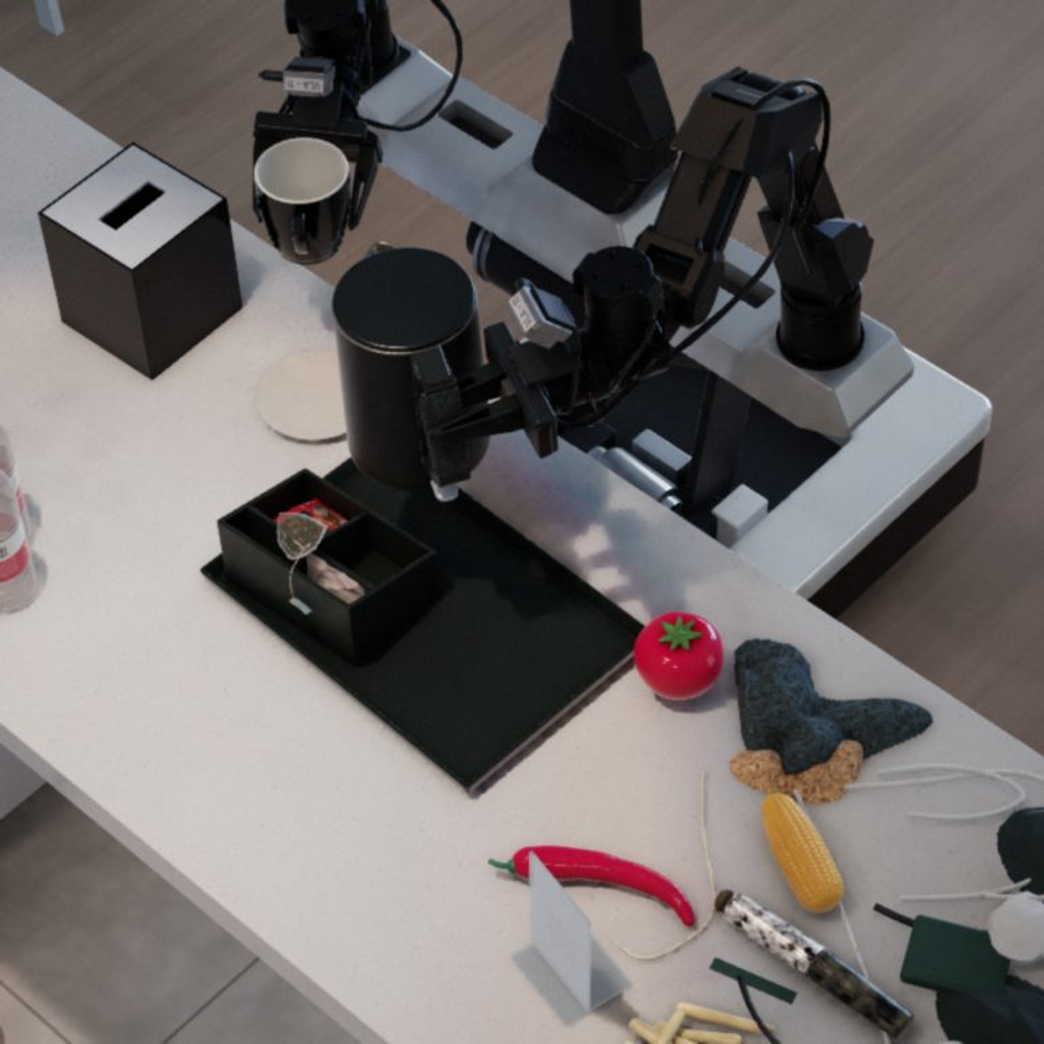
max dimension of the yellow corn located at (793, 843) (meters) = 0.11
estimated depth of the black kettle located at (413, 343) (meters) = 2.32
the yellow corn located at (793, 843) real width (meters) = 0.04
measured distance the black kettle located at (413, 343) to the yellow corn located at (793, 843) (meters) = 0.53
